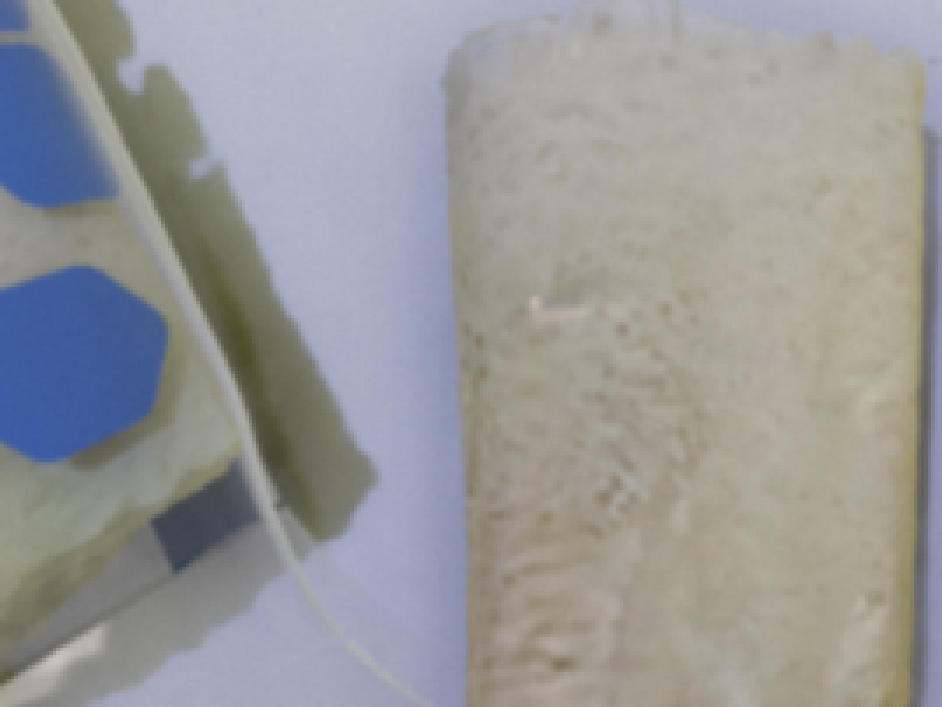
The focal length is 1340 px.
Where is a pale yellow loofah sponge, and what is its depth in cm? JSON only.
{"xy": [702, 204], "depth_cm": 16.2}
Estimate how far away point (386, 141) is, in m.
0.206
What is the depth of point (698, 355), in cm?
16.3
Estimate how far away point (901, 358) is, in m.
0.170
